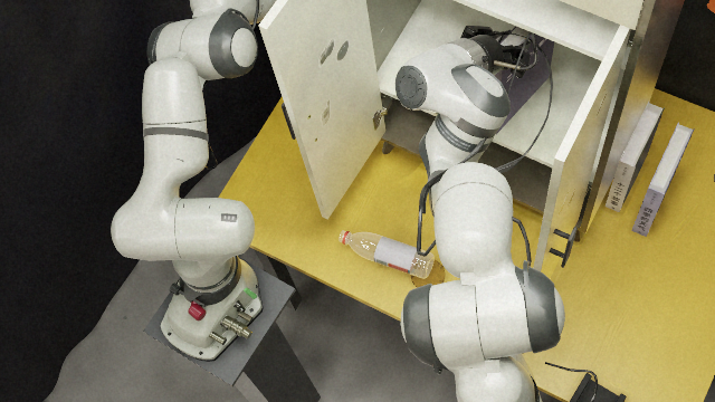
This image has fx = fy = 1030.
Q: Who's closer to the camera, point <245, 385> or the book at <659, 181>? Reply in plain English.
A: The book at <659, 181> is closer to the camera.
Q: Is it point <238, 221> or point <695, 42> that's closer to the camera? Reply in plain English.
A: Point <238, 221> is nearer.
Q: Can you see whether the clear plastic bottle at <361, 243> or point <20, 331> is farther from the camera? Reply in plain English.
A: Point <20, 331> is the more distant one.
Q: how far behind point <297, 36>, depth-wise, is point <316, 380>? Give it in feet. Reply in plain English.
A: Just about 4 feet.
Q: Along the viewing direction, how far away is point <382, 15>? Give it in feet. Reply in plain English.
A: Close to 7 feet.
